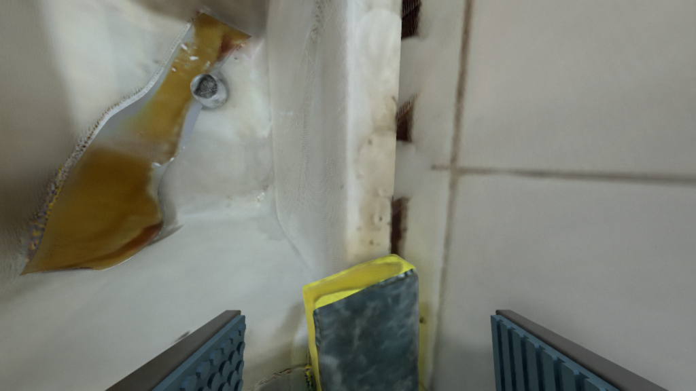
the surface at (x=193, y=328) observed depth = 14 cm.
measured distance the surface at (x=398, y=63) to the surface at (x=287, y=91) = 14 cm.
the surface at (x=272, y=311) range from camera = 15 cm.
